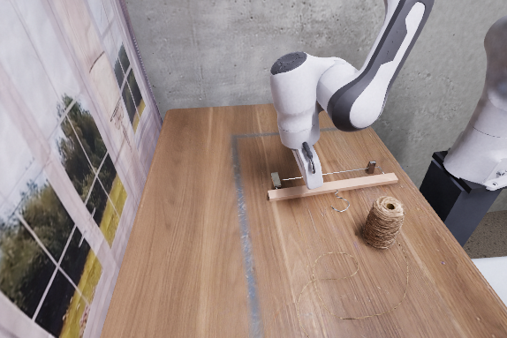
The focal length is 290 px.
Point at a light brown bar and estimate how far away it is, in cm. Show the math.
Pixel: (375, 181)
Endpoints: (268, 196), (397, 181)
Size in pixels = √((397 - 268)² + (196 - 181)²) = 130 px
Physical size ≈ 35.3 cm
Depth = focal length × physical size / size in pixels = 290 × 35.3 / 130 = 78.7 cm
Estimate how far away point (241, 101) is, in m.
1.145
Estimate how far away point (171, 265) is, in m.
0.601
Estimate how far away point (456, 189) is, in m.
0.815
